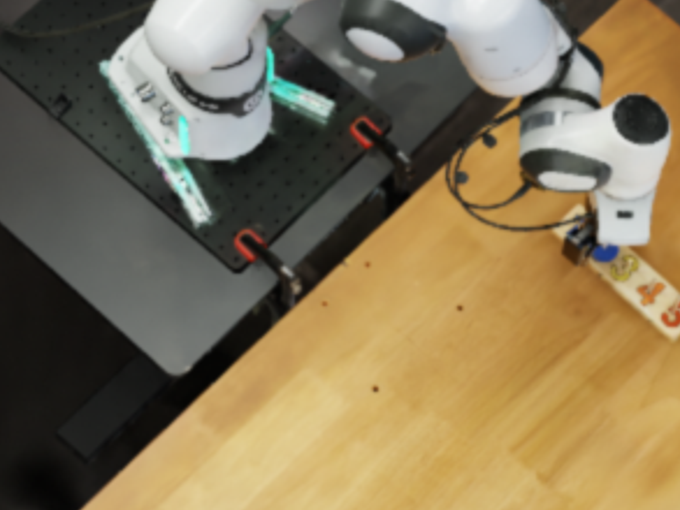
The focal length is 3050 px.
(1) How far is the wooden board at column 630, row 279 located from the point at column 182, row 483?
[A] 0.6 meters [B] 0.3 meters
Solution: A
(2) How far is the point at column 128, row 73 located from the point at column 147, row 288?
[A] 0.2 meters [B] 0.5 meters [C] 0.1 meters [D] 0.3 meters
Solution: D
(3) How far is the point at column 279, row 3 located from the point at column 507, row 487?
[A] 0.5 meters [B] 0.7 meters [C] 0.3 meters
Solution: B
